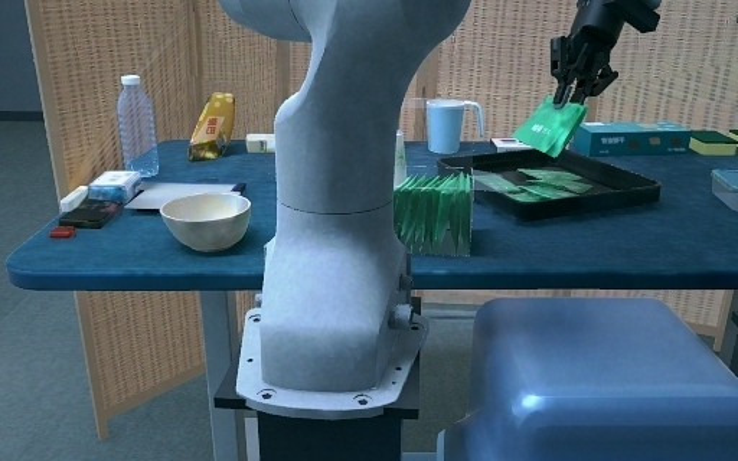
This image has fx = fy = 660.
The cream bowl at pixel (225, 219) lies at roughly 83cm from the camera.
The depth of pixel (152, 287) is 81cm.
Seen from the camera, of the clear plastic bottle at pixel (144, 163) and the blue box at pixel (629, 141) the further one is the blue box.
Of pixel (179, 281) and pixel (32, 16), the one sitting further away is pixel (32, 16).
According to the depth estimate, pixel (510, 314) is 64cm from the camera.
